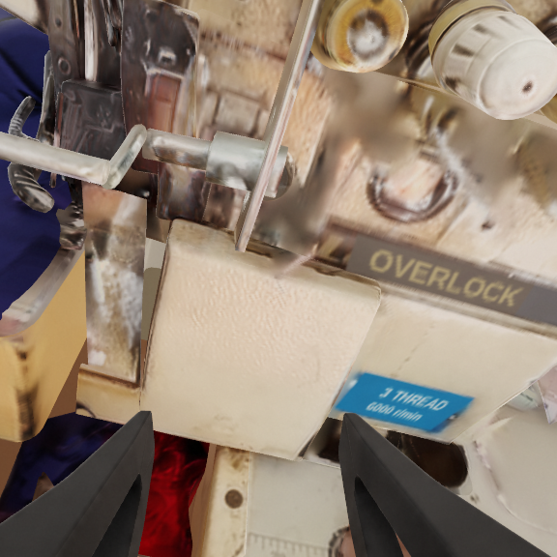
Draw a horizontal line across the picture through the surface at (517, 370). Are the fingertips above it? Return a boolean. False.
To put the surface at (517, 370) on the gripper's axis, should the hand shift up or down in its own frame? Shift down.
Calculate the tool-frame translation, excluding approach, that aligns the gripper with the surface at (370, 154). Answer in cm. Move the gripper 4 centimeters to the right and 6 centimeters up.
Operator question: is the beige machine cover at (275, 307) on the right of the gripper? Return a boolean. True
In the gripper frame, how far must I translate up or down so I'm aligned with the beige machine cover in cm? That's 1 centimeter up, gripper frame.
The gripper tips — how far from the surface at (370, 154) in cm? 9 centimeters.
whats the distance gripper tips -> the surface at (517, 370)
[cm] 14 centimeters, roughly.
